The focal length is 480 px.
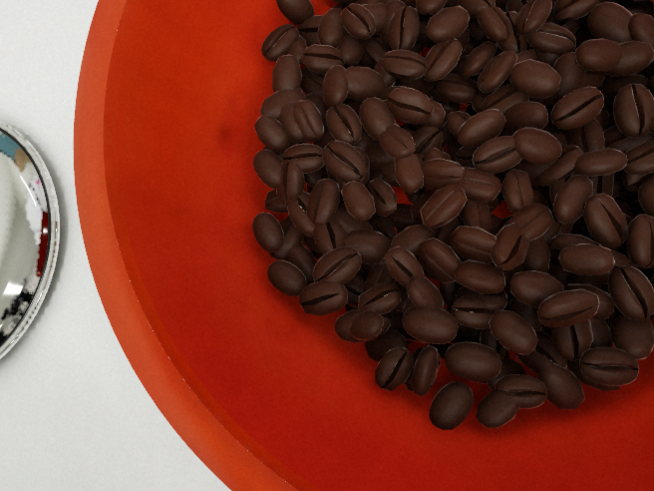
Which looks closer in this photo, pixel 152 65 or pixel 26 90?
pixel 152 65

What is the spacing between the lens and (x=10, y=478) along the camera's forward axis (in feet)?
0.465

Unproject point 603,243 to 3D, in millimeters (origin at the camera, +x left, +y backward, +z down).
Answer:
(-55, -95, 0)

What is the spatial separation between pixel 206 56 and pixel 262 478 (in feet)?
0.291

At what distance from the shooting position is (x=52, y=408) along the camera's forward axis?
0.143 m

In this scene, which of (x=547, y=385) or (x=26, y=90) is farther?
(x=26, y=90)

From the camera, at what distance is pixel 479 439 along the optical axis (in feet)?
0.305

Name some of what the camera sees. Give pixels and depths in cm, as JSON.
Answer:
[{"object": "coffee beans", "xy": [463, 81], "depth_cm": 11.4}]

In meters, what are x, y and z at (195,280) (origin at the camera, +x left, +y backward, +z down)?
(0.026, -0.095, 0.007)

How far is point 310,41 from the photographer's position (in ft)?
0.395

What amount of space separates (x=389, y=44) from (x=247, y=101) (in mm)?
37

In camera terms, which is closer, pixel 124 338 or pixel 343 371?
pixel 124 338

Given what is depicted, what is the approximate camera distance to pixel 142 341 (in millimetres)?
79

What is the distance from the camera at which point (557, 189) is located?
100 millimetres

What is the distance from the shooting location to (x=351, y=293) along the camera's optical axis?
109mm

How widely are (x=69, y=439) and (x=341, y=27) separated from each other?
0.137 metres

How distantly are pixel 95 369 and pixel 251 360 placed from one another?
77mm

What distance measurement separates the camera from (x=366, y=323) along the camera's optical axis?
98 millimetres
